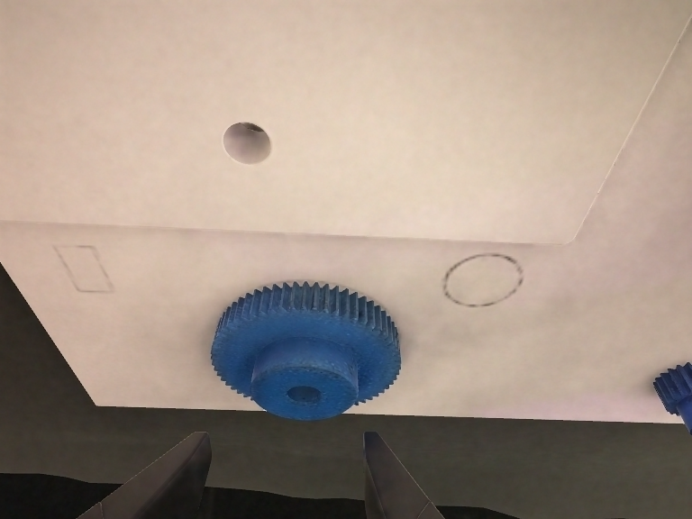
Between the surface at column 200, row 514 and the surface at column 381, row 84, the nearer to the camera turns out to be the surface at column 381, row 84.
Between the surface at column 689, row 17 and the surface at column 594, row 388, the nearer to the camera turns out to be the surface at column 689, row 17.
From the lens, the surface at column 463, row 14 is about 2.9 inches away.
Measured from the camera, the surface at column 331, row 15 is 2.9 inches away.
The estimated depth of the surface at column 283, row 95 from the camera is 3.3 inches.
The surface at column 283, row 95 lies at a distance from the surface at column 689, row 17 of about 2.7 inches.
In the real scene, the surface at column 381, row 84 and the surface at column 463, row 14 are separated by 0.7 inches, point to point.
